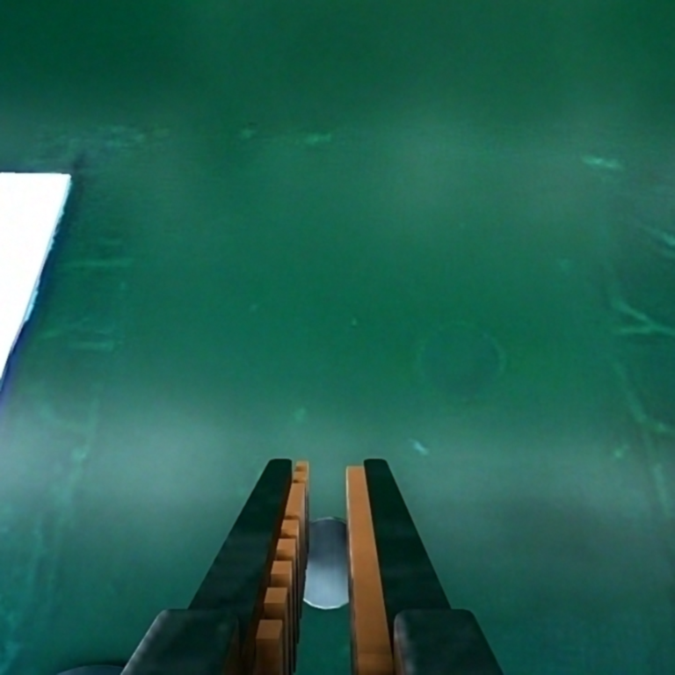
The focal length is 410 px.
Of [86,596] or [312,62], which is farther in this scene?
[312,62]

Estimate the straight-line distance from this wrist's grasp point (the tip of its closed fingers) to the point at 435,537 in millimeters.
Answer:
60

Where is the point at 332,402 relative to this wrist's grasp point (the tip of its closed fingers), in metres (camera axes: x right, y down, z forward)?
(0.000, -0.009, 0.055)

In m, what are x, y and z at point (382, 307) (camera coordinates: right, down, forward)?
(0.015, -0.010, 0.137)

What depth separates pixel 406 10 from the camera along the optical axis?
177mm

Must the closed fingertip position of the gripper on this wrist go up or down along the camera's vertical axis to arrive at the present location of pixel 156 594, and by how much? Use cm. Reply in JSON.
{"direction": "down", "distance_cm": 4.2}

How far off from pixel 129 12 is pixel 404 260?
167 mm

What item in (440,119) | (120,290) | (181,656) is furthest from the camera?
(440,119)

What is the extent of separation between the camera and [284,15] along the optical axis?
6.96 inches

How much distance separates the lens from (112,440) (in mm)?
125

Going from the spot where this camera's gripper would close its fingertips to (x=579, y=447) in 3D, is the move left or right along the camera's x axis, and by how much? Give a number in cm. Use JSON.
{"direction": "right", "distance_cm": 7.5}

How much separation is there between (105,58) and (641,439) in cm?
24.5

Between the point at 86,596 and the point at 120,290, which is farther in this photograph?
the point at 120,290

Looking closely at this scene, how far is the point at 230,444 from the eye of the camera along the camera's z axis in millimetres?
124

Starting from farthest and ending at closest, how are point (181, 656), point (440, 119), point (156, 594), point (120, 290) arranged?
point (440, 119) > point (120, 290) > point (156, 594) > point (181, 656)

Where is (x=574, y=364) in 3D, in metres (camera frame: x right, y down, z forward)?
(0.076, 0.009, 0.131)

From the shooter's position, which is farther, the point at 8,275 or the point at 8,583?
the point at 8,275

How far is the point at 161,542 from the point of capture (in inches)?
4.59

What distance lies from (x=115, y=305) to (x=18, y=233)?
47mm

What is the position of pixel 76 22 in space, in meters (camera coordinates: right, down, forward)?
(-0.113, -0.137, 0.177)

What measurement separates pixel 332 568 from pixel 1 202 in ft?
0.56

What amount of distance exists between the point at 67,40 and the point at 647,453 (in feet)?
0.88

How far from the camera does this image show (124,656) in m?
0.11

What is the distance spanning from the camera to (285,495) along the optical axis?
0.205ft

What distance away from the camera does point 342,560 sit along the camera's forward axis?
0.236 ft

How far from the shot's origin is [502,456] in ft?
0.40

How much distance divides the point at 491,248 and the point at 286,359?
8.2 cm
